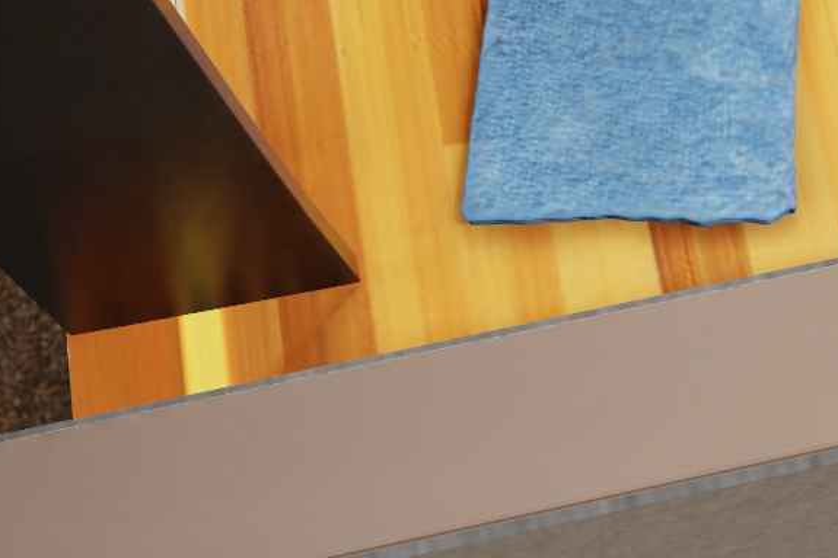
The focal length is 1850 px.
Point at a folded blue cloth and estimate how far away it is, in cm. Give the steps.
Pixel: (639, 79)
Opposite edges: (478, 70), (796, 79)
Apparent size = sqrt((796 - 478)^2 + (79 - 70)^2) = 318 px
Physical size ≈ 10.3 cm
Distance = focal length * physical size / apparent size = 1850 * 10.3 / 318 = 59.9 cm
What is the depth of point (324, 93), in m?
0.60
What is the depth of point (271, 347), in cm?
57.2
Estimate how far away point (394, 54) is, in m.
0.61
